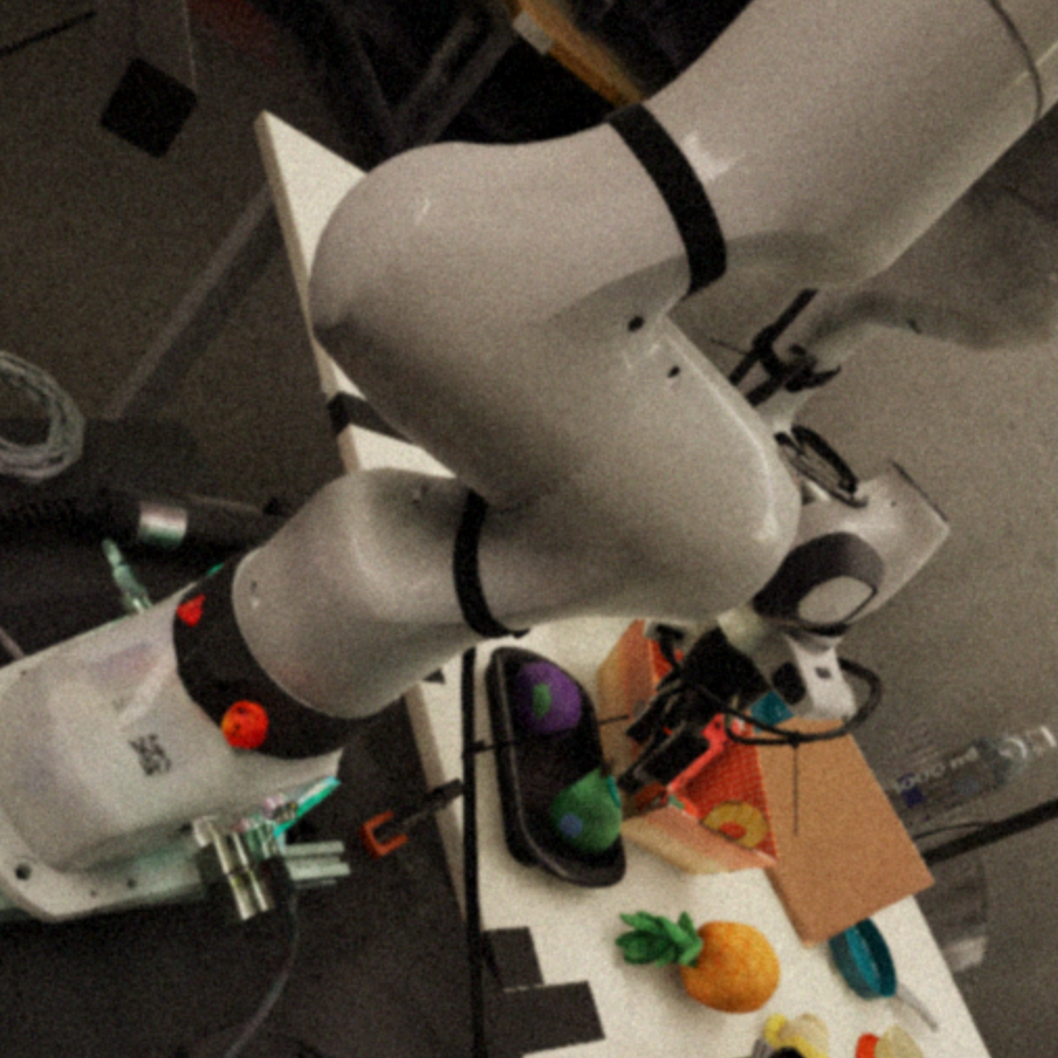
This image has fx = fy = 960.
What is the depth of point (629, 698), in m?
1.042
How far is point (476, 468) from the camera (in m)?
0.399
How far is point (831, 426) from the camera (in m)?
2.049
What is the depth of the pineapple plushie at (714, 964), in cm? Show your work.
True size ~ 15.9 cm
Opposite edges: (618, 946), (780, 977)
Size in pixels = sqrt((780 - 618)**2 + (977 - 946)**2) = 165 px
Distance = focal length * true size / size in pixels = 960 * 15.9 / 165 = 92.5 cm
